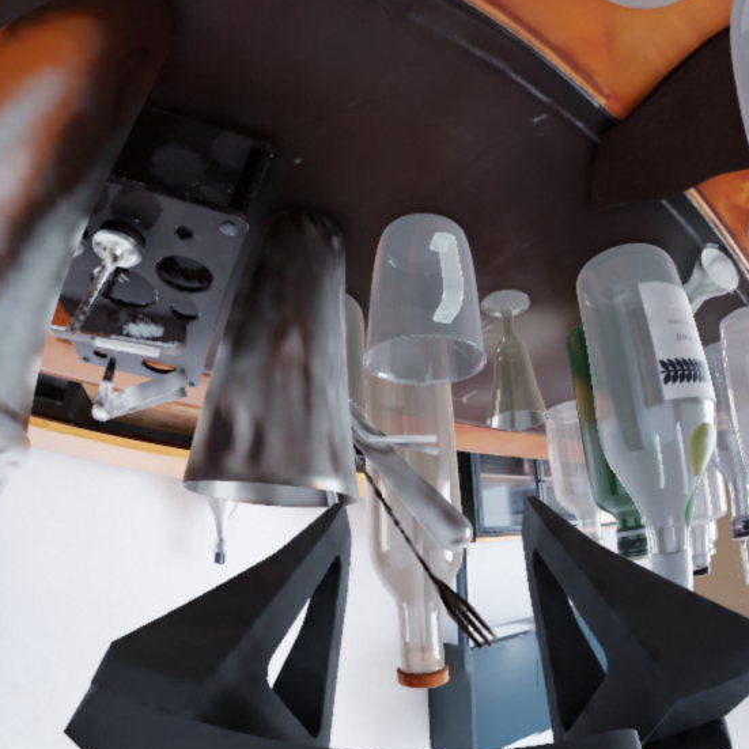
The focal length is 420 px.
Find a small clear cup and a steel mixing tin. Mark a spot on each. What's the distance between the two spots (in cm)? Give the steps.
Small clear cup: pixel (423, 321), depth ≈ 21.3 cm
Steel mixing tin: pixel (261, 378), depth ≈ 18.2 cm
Difference in the image plane ≈ 7.9 cm
Depth difference = 21.3 − 18.2 = 3.1 cm
Distance = √(difference in the image plane² + depth difference²) = √(7.9² + 3.1²) = 8.5 cm
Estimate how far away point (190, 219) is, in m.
0.16
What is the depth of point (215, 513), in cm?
130.1
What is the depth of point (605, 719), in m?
0.05
